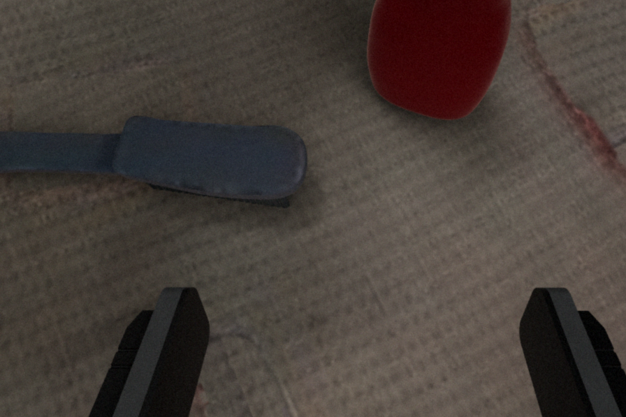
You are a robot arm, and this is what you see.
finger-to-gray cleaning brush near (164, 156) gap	177 millimetres
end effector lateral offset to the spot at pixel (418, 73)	31 millimetres to the right
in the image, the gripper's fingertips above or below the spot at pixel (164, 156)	below
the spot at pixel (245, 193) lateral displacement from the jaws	62 millimetres to the left
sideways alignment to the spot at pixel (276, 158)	46 millimetres to the left
